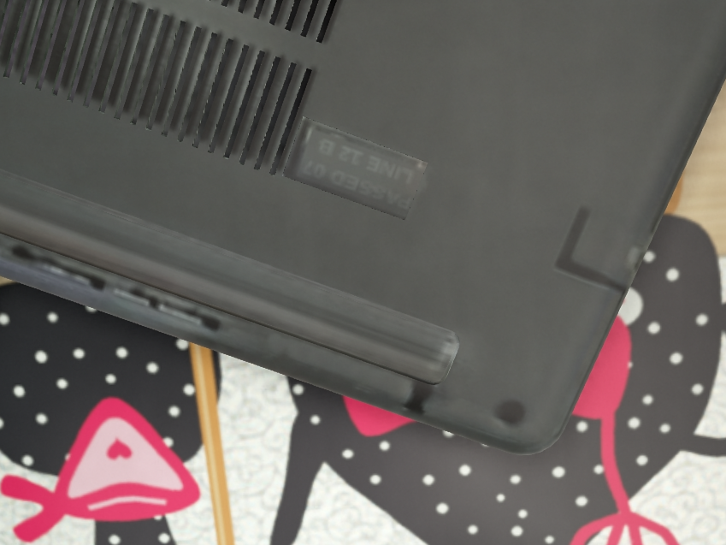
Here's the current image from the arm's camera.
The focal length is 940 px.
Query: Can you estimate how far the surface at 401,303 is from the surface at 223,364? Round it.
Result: 5 cm
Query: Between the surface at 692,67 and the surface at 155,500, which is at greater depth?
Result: the surface at 155,500
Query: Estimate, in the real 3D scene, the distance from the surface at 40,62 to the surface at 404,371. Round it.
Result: 9 cm
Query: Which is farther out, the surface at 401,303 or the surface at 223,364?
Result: the surface at 223,364
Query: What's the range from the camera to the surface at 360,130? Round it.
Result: 17 cm
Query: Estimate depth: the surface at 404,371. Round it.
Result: 18 cm
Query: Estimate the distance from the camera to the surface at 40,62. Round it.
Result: 17 cm
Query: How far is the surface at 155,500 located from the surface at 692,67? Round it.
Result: 15 cm
